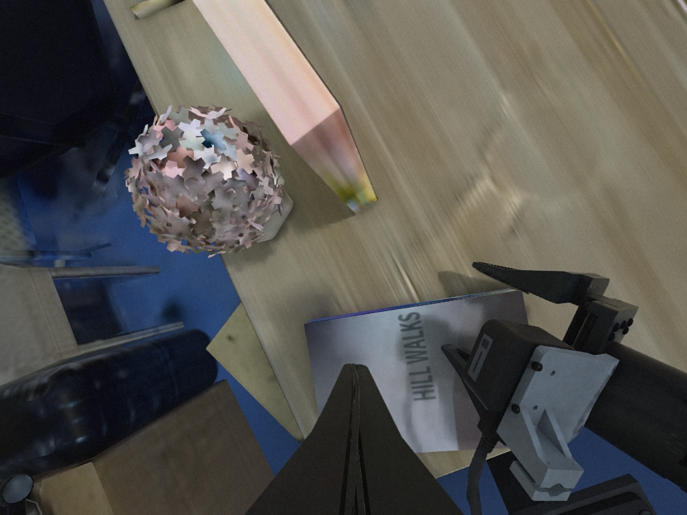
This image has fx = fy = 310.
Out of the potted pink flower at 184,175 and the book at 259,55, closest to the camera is the book.
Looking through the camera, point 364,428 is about 6 centimetres away.
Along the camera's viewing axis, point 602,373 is 15 centimetres out.
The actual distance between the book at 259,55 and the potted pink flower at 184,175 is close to 10 centimetres.
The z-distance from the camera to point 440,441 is 31 centimetres.
